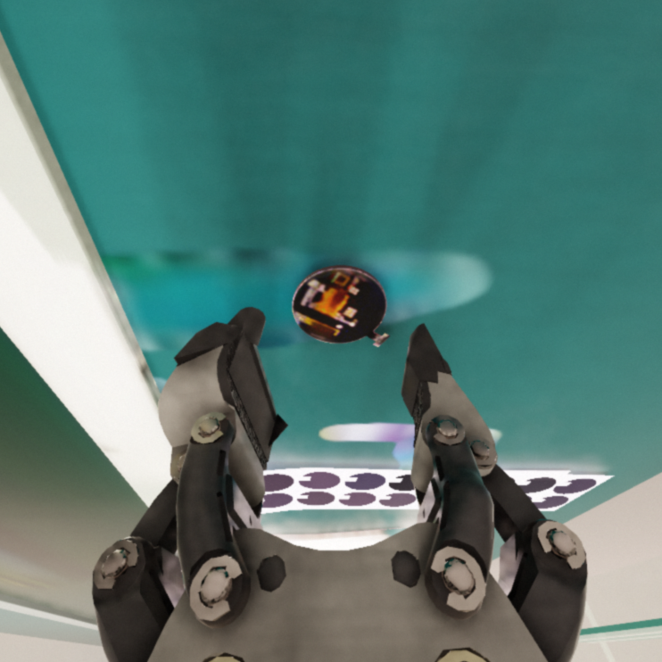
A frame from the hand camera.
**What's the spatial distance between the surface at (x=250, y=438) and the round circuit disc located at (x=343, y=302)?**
approx. 0.074 m

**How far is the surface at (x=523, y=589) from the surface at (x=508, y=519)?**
approx. 0.016 m

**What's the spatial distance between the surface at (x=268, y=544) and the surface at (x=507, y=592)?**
approx. 0.052 m

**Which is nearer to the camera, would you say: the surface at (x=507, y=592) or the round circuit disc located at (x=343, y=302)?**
the surface at (x=507, y=592)

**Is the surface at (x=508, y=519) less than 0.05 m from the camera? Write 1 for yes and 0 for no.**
0

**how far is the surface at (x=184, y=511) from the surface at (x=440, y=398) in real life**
approx. 0.075 m

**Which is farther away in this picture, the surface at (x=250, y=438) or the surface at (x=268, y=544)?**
the surface at (x=250, y=438)

